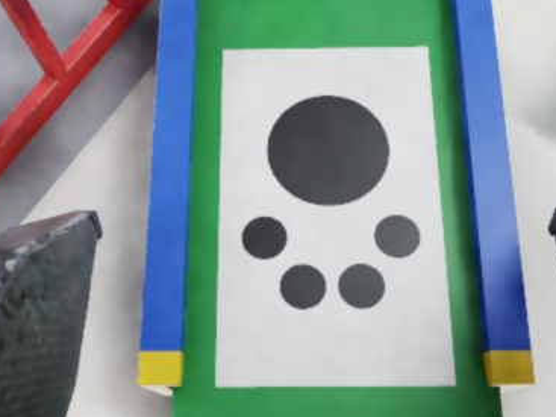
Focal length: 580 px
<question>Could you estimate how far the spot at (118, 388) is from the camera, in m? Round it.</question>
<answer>I'd say 0.12 meters.</answer>
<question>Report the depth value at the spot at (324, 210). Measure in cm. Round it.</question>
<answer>The camera is 12 centimeters from the spot at (324, 210).</answer>
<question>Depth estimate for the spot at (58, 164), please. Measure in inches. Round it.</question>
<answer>About 6 inches.</answer>
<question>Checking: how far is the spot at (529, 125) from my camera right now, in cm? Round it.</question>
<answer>Close to 15 centimeters.</answer>
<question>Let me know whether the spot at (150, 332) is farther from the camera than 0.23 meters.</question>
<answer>nope</answer>
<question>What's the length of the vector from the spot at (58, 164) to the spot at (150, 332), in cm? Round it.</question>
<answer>Somewhere around 6 centimeters.</answer>
